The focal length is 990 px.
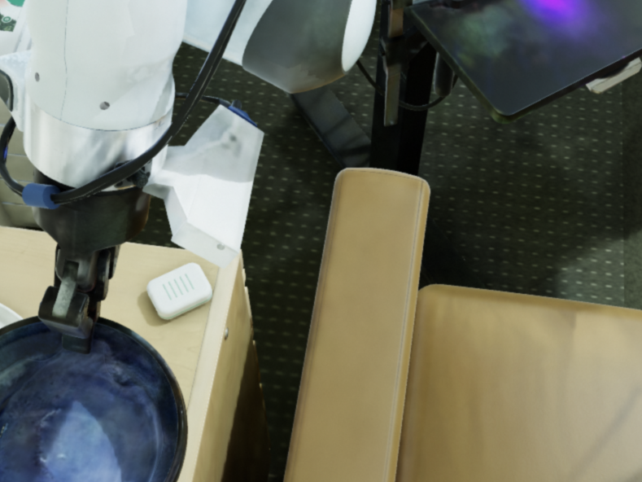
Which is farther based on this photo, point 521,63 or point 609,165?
point 609,165

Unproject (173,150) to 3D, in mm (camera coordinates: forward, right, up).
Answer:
(643, -95, 58)

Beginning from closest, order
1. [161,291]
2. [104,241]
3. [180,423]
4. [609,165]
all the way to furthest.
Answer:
[104,241]
[180,423]
[161,291]
[609,165]

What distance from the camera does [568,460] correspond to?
1165 millimetres

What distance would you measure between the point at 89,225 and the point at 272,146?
4.401 feet

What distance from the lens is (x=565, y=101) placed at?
2.009 meters

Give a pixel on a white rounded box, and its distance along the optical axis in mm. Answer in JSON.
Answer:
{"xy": [186, 285], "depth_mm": 970}

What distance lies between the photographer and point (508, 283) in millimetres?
1800

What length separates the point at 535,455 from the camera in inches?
46.04

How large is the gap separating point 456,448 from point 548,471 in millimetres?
110

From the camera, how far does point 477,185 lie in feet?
6.258

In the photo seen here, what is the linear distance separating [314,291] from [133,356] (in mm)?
1065

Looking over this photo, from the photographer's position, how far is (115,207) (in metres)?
0.621

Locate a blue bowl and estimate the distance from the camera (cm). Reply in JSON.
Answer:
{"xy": [61, 464], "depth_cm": 73.2}

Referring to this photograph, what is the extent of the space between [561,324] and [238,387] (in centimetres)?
43.2

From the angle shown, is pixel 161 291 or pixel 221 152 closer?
pixel 221 152

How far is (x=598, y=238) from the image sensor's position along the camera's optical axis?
1847 mm

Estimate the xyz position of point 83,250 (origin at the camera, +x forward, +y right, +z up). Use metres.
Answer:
(0.638, -0.152, -0.006)

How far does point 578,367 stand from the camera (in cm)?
122.6
